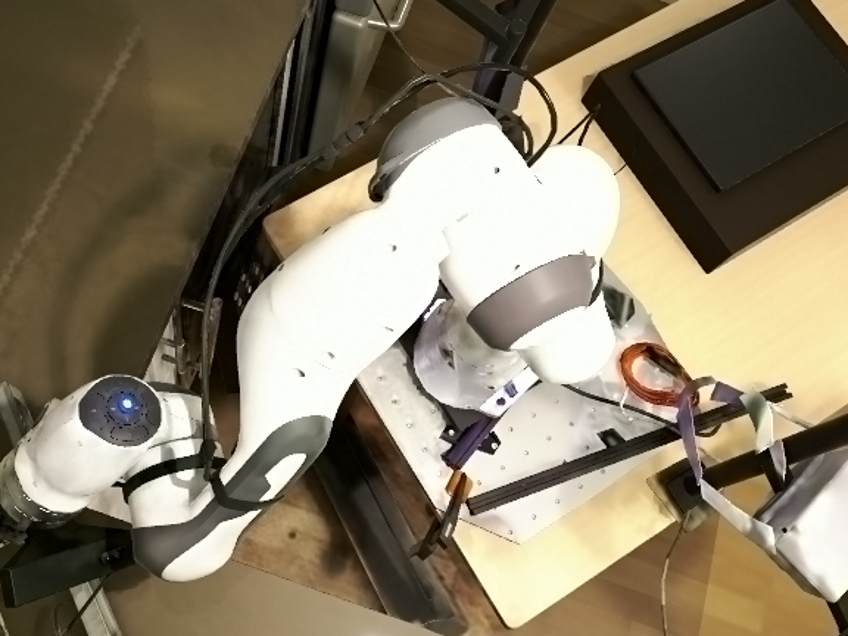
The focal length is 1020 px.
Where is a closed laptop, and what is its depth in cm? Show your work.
Pixel: (778, 86)
Edge pixels: (715, 29), (786, 154)
Size in pixels = √((786 - 715)² + (154 - 29)²) = 144 px
Actual size ≈ 23.9 cm
Distance from the camera = focal length × actual size / size in pixels = 1020 × 23.9 / 144 = 169.3 cm
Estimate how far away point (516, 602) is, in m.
1.38
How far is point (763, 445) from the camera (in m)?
1.23
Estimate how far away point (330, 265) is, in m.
0.77
